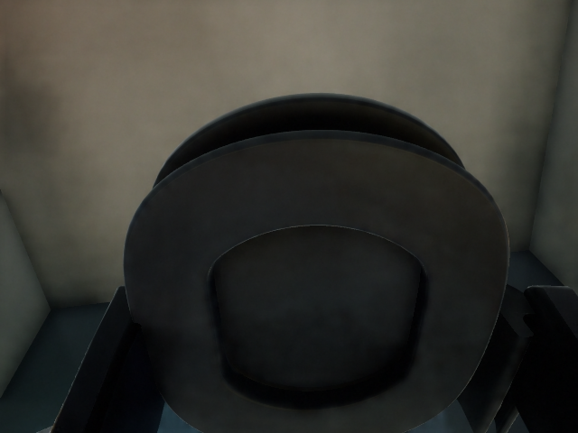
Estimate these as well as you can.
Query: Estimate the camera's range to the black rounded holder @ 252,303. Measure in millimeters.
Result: Roughly 73 millimeters
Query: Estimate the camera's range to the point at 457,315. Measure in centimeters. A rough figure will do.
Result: Roughly 7 centimeters
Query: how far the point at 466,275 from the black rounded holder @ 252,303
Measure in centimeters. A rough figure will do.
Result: Roughly 3 centimeters
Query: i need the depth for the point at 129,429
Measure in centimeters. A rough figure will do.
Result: Roughly 7 centimeters
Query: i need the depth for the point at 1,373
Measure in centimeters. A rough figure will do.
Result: Roughly 19 centimeters
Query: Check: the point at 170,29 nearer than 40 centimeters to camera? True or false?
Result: True
